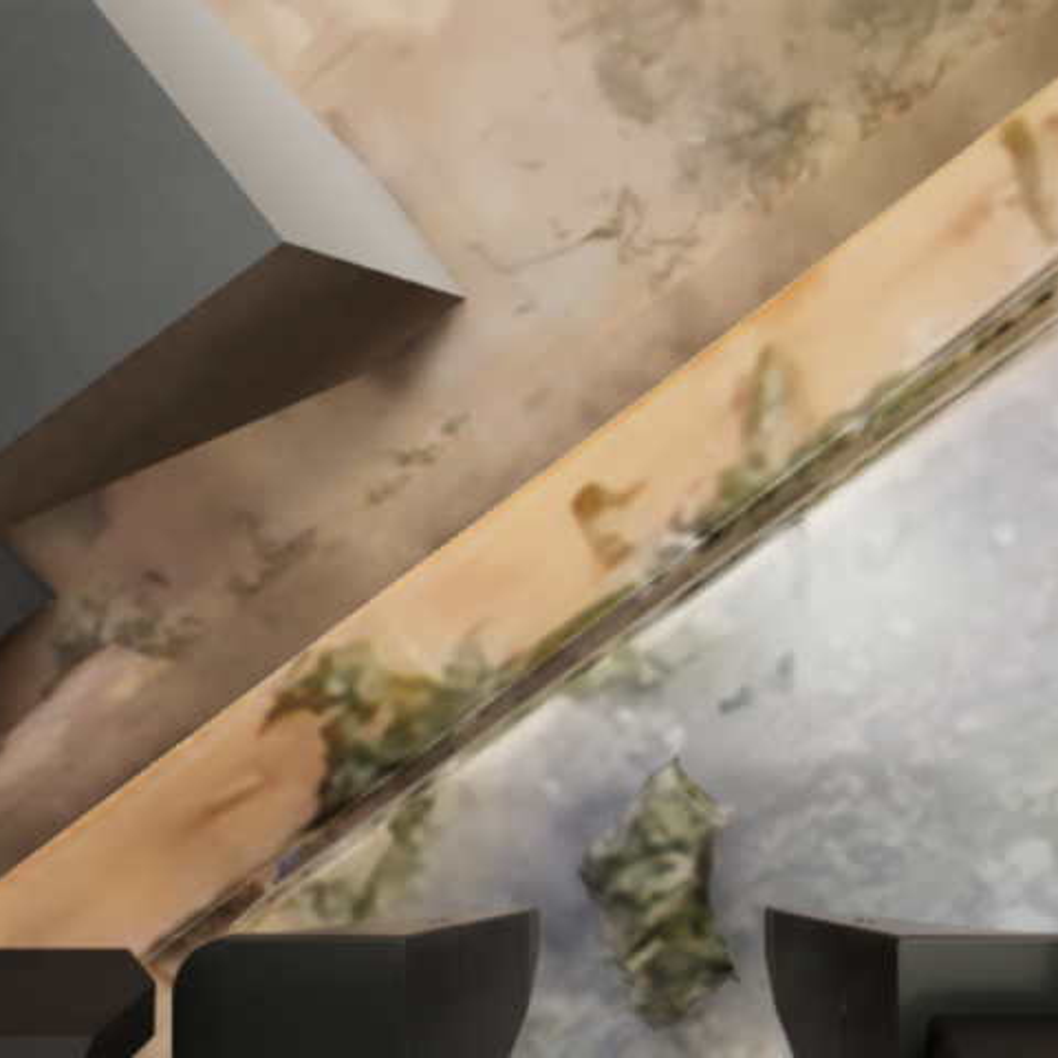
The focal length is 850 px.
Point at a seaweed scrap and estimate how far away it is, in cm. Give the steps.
Position in the image: (651, 926)
Edge pixels: (655, 771), (661, 1027)
Size in the image = sqrt((661 - 655)^2 + (1027 - 771)^2) = 256 px
Physical size: about 5.5 cm
Depth = focal length * physical size / size in the image = 850 * 5.5 / 256 = 18.3 cm
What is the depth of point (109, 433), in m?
0.236
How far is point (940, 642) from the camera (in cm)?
19.0
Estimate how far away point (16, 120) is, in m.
0.160
